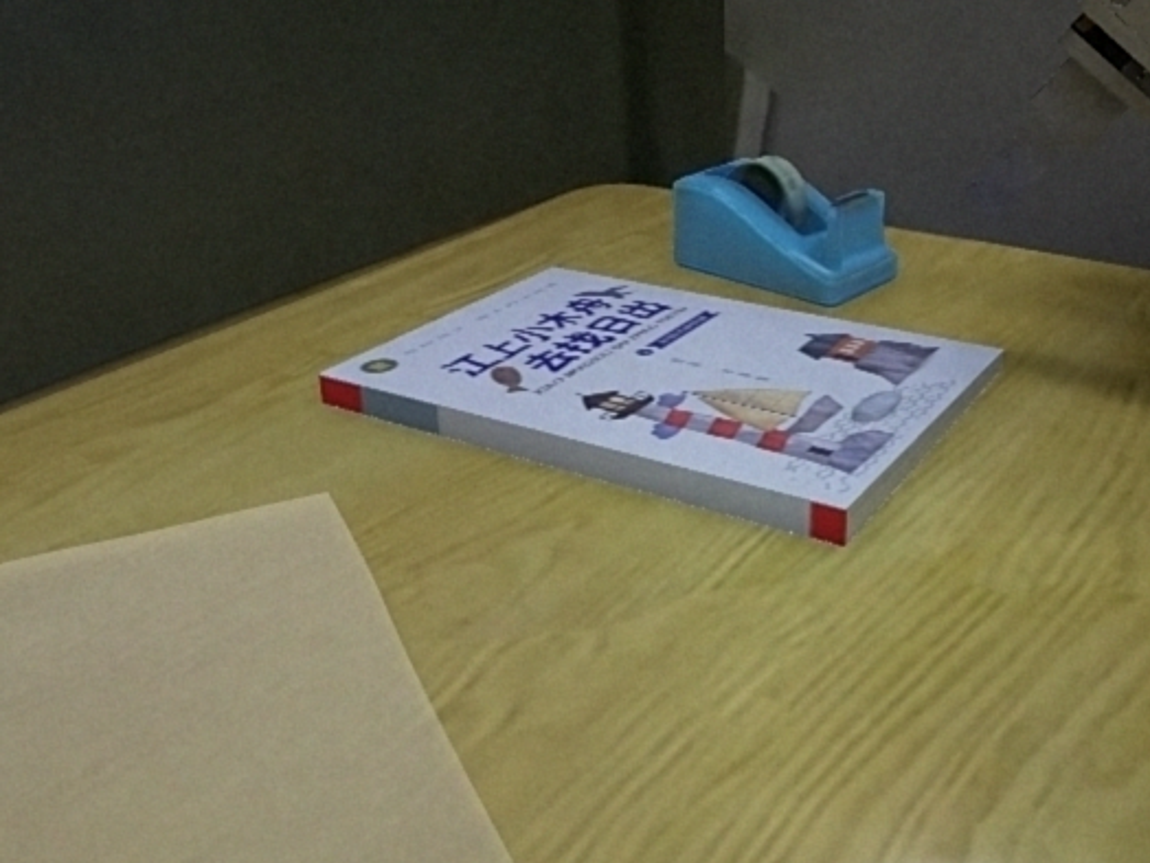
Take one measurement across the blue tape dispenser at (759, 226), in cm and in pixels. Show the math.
Physical span ≈ 10.4 cm
Opposite edges: (673, 206), (897, 259)
Apparent span = √((897 - 673)² + (259 - 206)²) = 230 px
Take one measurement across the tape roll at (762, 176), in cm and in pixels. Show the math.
Physical span ≈ 3.4 cm
Opposite edges: (747, 162), (807, 207)
Apparent span = √((807 - 747)² + (207 - 162)²) = 75 px
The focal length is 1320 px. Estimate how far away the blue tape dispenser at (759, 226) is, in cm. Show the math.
Distance = focal length · physical span / apparent span = 1320 · 10.4 / 230 = 59.7 cm
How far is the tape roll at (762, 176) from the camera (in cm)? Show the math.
Distance = focal length · physical span / apparent span = 1320 · 3.4 / 75 = 59.8 cm
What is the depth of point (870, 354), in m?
0.495
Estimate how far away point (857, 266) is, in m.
0.567
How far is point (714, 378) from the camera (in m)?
0.474
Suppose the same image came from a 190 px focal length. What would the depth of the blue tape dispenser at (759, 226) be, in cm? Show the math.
Distance = focal length · physical span / apparent span = 190 · 10.4 / 230 = 8.6 cm
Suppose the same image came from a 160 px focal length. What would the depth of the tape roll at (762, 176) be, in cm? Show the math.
Distance = focal length · physical span / apparent span = 160 · 3.4 / 75 = 7.3 cm
